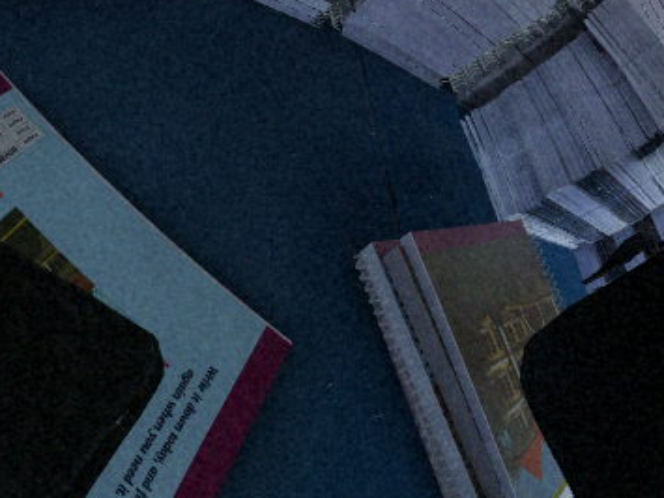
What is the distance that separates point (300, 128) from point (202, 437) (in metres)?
0.30

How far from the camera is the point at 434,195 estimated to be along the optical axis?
1.670 feet

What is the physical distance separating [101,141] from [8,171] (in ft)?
0.27

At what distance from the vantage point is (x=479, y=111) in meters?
0.65

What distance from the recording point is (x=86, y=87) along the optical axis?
28.0 cm

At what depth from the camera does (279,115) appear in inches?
15.74

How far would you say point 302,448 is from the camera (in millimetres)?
266

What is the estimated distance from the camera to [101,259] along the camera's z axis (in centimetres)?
22.3

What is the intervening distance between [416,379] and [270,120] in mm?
270

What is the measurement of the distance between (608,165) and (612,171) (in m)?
0.02

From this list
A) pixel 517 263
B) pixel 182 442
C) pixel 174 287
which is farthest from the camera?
pixel 517 263

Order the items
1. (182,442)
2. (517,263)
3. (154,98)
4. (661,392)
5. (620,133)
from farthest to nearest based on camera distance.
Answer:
(620,133)
(517,263)
(154,98)
(182,442)
(661,392)

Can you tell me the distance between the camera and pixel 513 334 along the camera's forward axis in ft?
1.16

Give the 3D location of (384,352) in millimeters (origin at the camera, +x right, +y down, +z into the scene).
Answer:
(44, 89, 349)

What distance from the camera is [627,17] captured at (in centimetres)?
41.7

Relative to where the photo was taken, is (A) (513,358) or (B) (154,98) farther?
(A) (513,358)

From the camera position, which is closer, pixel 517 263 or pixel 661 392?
pixel 661 392

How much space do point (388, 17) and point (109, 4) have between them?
0.37 meters

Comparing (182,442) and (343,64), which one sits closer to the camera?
(182,442)

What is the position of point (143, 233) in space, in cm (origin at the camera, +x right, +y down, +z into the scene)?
(-12.0, -1.0, 24.8)

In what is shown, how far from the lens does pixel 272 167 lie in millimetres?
364

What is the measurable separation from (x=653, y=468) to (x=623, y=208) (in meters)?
0.72

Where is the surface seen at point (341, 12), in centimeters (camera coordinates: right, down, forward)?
(0.7, -34.4, 54.3)
